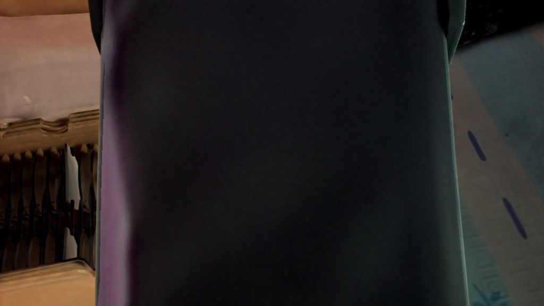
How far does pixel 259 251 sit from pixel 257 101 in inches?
1.15

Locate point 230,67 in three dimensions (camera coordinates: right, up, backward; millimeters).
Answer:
(-8, 17, -113)

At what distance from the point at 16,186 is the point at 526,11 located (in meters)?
0.52

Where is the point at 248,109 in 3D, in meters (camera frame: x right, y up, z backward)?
(-0.005, 0.009, -0.112)

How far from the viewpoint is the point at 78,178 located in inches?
17.83

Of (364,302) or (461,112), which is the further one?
(461,112)

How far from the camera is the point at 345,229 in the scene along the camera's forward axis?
10.7cm

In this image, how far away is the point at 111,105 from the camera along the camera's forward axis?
111mm

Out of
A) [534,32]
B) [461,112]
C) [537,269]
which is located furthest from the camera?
[534,32]

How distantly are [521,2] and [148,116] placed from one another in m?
0.58

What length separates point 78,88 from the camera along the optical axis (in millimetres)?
492

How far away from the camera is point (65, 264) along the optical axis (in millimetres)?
320

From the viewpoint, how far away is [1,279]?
0.32 m

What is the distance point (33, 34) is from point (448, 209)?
51.9 cm

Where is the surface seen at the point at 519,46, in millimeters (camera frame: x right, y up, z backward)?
(253, 109, -583)

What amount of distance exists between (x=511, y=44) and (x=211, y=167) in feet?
1.81

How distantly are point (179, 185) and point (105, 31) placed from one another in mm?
36

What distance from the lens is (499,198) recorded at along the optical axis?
1.575 feet

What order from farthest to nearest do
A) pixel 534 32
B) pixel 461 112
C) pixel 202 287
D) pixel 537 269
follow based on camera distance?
pixel 534 32, pixel 461 112, pixel 537 269, pixel 202 287

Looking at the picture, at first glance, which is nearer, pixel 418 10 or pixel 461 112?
pixel 418 10

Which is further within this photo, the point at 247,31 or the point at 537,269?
the point at 537,269

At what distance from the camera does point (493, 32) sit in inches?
23.13

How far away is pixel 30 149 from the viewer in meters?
0.47
